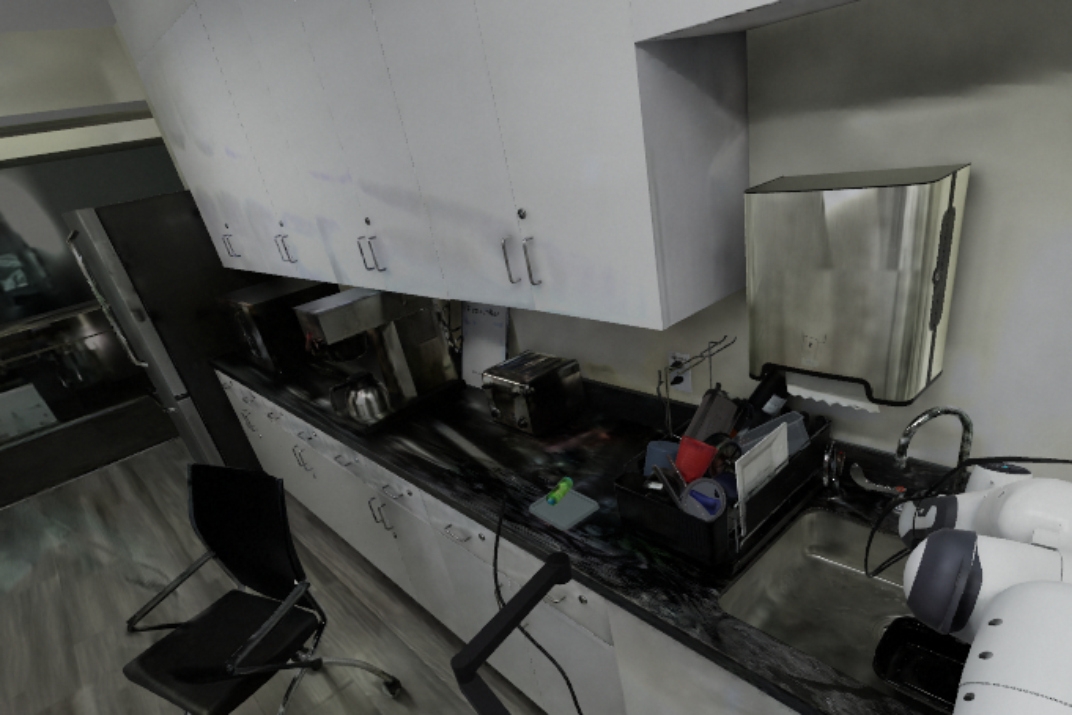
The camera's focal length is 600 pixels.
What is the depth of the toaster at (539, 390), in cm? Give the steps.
Physical size ≈ 32.5 cm
Edge pixels: (491, 413), (580, 371)
Apparent size = √((580 − 491)² + (413 − 371)²) = 98 px
Depth = focal length × physical size ÷ apparent size = 600 × 32.5 ÷ 98 = 199.0 cm
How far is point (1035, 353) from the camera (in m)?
1.040
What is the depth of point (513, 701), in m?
2.089
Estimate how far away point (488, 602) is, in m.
1.843
